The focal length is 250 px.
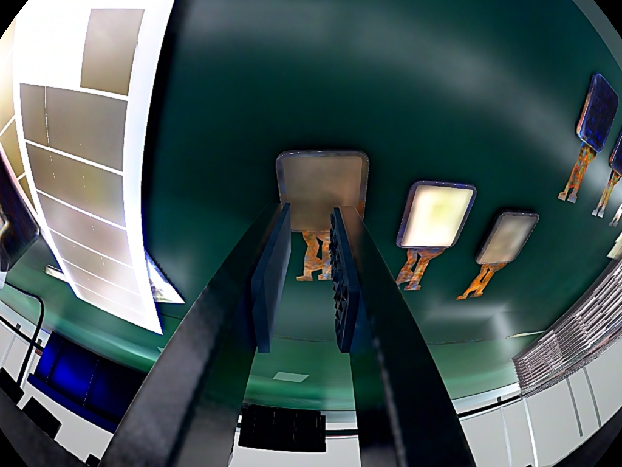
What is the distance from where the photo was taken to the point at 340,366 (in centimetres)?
24.3

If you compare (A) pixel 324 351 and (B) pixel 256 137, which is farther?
(A) pixel 324 351

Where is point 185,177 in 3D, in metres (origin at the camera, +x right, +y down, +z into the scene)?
(-0.054, -0.024, 0.097)

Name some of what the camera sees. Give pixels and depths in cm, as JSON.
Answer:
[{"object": "grey-beige screen", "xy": [506, 230], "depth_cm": 10.6}, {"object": "sticker sheet", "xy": [105, 169], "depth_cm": 8.6}, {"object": "grey-beige sticker", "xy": [110, 38], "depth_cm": 4.9}]

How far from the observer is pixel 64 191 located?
0.092 metres

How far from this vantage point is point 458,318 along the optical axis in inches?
6.95

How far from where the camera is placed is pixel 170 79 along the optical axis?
69 mm

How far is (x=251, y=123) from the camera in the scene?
8.3cm

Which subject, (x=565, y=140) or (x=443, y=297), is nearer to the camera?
(x=565, y=140)

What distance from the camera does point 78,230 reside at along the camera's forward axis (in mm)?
111

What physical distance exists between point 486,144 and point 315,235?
85 mm

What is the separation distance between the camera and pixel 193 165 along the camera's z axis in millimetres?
94

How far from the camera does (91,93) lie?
6.2 centimetres

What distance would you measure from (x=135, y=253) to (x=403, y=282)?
0.521ft

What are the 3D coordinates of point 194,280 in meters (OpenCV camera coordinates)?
(-0.073, 0.029, 0.145)

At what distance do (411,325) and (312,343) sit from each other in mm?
185

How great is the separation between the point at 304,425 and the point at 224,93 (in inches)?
23.24

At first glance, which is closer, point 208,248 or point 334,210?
point 334,210
